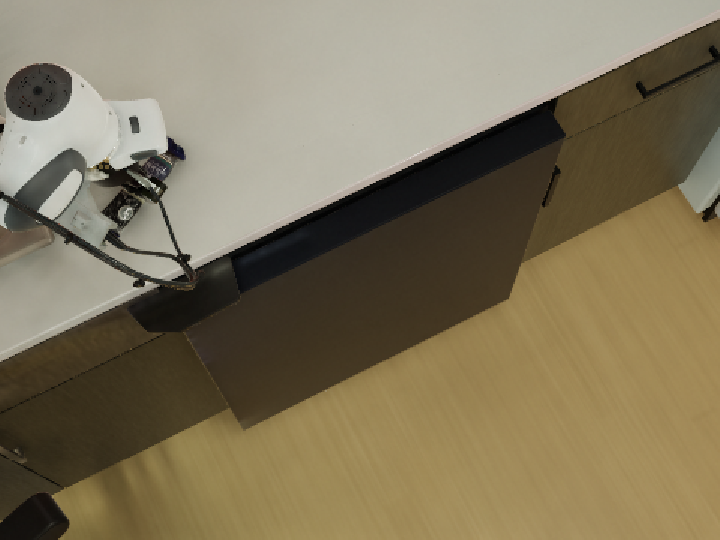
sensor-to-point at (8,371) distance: 1.45 metres
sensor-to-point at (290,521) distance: 2.16 metres
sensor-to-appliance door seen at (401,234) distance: 1.57 metres
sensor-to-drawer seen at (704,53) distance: 1.66 metres
